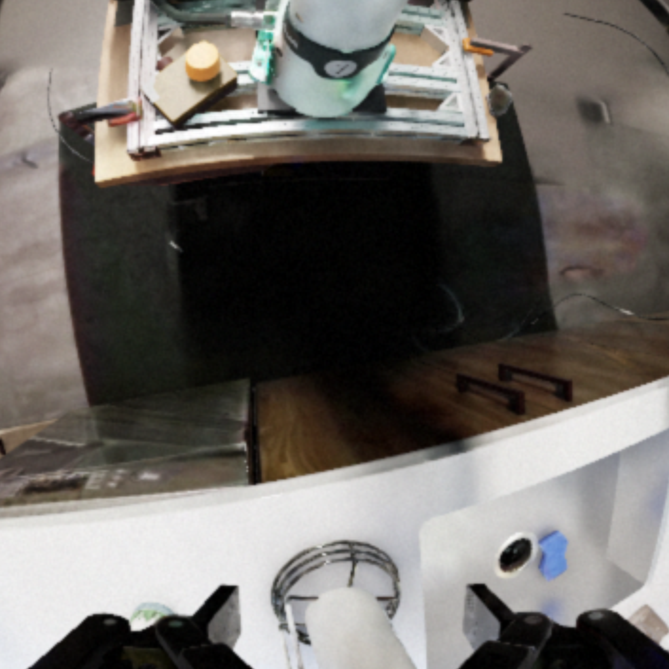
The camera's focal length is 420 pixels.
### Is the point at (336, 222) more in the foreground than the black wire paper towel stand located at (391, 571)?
no

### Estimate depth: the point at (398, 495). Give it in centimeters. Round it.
around 46 centimeters

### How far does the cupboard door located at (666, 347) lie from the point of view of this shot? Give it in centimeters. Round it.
around 85 centimeters

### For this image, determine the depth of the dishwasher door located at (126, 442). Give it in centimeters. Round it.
around 68 centimeters

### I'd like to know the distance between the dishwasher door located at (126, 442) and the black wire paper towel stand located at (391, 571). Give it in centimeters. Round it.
around 52 centimeters

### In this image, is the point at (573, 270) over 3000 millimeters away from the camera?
no

